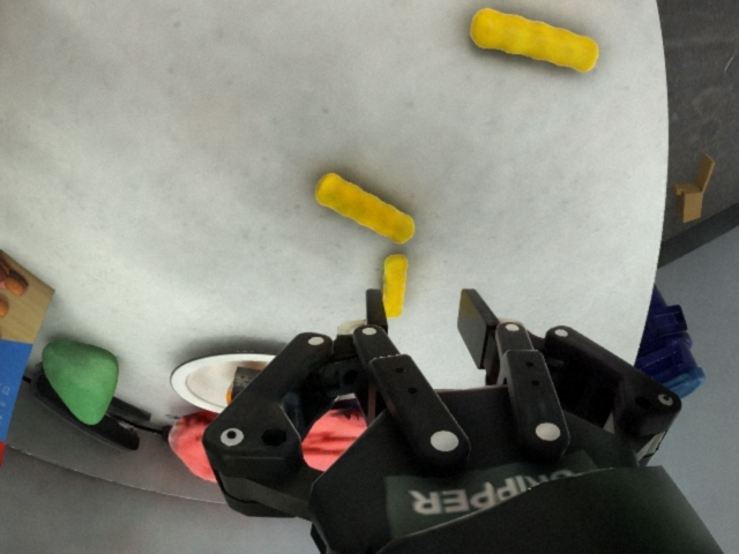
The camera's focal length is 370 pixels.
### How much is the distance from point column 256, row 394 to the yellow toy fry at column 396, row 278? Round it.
12 cm.

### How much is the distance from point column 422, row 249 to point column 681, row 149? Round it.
168 cm.

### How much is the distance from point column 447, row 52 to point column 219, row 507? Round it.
64 cm.

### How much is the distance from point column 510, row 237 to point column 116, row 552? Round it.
57 cm.

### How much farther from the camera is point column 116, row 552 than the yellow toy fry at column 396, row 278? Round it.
10 cm.

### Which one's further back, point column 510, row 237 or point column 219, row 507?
Point column 219, row 507.

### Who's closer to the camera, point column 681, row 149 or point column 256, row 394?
Point column 256, row 394.

